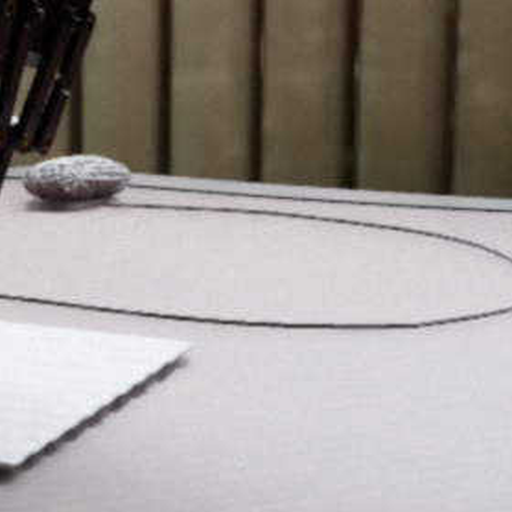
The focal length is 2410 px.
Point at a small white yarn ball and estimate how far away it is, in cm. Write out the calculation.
Location: (72, 186)
Opposite edges: (23, 179), (130, 179)
Span in pixels = 130 − 23 = 107 px
Physical span ≈ 5.4 cm
Depth = focal length × physical span / span in pixels = 2410 × 5.4 / 107 = 121.6 cm
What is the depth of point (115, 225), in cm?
115.2
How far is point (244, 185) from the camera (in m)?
1.242
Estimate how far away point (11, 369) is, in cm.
88.3
